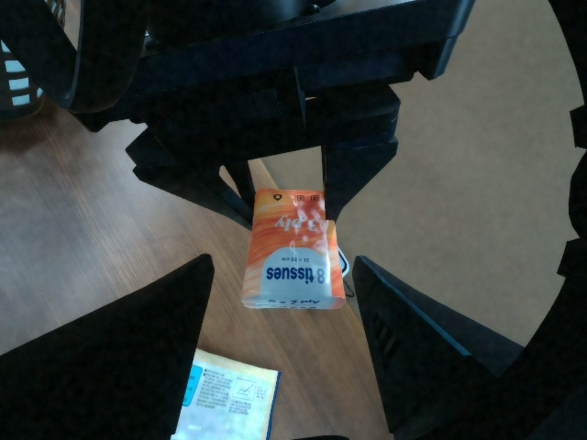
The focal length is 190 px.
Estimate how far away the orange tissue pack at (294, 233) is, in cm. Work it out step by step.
Physical size ≈ 7.1 cm
Edge pixels: (293, 307), (295, 189)
Apparent size = √((295 − 293)² + (307 − 189)²) = 118 px
Depth = focal length × physical size / apparent size = 190 × 7.1 / 118 = 11.4 cm
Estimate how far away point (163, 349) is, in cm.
6.3
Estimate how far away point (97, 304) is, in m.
0.22
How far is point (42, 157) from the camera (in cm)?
24.3
